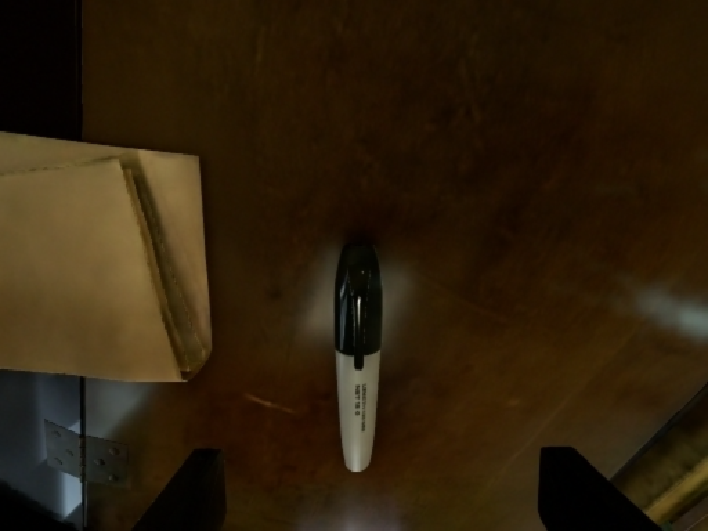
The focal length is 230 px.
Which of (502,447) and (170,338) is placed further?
(502,447)

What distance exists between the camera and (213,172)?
0.321ft

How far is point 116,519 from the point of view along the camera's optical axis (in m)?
0.17

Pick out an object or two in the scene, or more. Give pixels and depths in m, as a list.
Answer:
- marker [361,432]: 0.122 m

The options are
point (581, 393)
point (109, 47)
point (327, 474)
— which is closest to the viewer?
point (109, 47)

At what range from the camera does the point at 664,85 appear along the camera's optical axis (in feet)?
0.29

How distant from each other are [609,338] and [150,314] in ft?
0.72

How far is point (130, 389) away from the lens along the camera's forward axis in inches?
5.23

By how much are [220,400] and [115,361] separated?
0.182 ft

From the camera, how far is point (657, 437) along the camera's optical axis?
0.18 meters

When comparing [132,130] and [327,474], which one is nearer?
[132,130]

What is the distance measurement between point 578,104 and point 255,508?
0.957 ft

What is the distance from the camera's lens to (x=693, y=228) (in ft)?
0.34

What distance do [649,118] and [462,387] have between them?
0.14 meters

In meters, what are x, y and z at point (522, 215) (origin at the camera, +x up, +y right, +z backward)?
(0.022, 0.074, -0.102)

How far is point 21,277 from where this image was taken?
0.11 m

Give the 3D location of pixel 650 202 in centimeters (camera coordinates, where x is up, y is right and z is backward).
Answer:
(2.7, 12.8, -10.0)

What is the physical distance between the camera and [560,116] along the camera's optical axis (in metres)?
0.09
